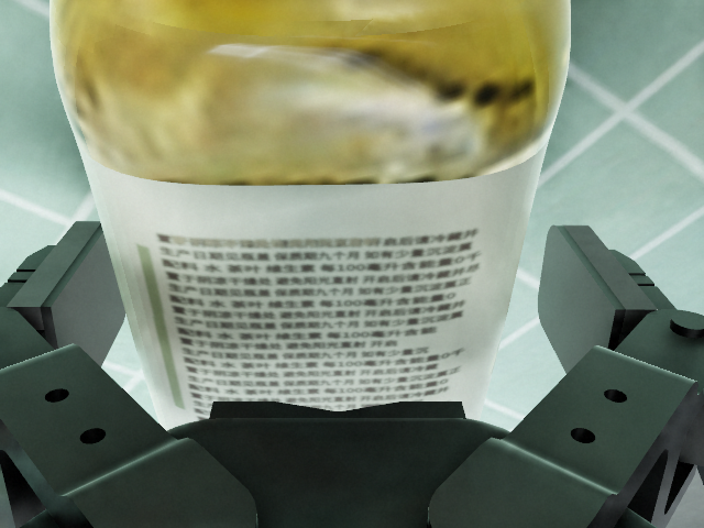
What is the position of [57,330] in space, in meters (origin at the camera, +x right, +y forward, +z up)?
(-0.045, 0.112, -0.010)

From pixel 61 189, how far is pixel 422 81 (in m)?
0.109

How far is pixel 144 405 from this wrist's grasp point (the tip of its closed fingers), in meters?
0.103

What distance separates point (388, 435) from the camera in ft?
0.277

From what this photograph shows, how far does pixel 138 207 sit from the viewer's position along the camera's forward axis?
9.0 cm

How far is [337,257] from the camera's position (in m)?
0.095

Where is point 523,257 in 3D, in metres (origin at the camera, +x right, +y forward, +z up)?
(0.043, 0.184, 0.002)

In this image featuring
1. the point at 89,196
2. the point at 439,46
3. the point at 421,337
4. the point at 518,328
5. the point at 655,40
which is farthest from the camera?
the point at 518,328

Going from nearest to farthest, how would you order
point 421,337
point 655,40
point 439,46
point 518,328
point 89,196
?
point 439,46, point 421,337, point 655,40, point 89,196, point 518,328

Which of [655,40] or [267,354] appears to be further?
[655,40]

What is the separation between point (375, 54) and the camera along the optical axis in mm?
75

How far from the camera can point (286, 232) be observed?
9.1 centimetres

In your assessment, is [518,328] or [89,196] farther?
[518,328]

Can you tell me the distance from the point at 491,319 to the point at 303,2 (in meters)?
0.058

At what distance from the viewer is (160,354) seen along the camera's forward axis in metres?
0.113

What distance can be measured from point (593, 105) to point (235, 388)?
0.092 m

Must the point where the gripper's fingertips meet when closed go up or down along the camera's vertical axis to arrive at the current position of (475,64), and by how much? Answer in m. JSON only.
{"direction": "up", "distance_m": 0.019}

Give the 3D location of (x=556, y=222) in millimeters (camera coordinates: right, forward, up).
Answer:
(49, 175, 10)

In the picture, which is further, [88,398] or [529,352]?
[529,352]

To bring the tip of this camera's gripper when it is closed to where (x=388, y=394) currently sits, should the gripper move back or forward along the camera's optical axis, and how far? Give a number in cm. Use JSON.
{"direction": "back", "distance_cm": 3.7}

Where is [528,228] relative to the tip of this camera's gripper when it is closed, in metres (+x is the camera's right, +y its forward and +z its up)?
(0.046, 0.021, 0.006)

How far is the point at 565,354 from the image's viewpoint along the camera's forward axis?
0.445 ft

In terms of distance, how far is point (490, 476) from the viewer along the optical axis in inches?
2.61

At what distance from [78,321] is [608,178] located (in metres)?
0.115

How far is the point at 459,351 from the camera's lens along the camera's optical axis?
11.3 cm

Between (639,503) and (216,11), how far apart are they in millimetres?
75
